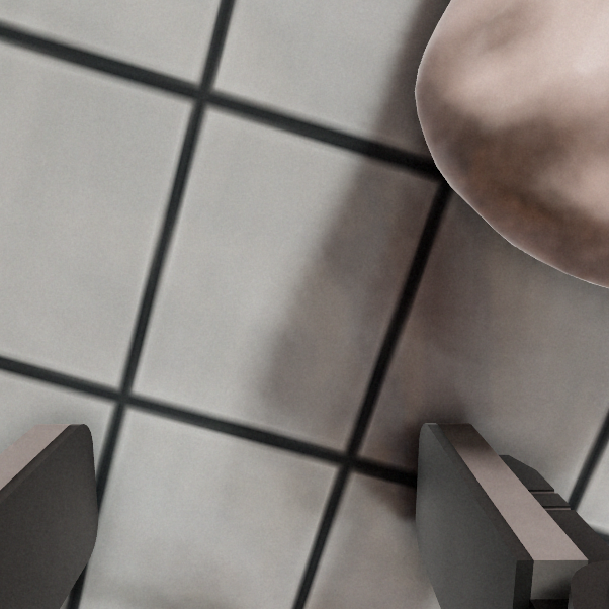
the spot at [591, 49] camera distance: 2in
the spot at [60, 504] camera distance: 3in
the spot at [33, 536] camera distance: 3in
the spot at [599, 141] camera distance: 2in
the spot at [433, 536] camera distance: 3in
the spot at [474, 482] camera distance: 3in
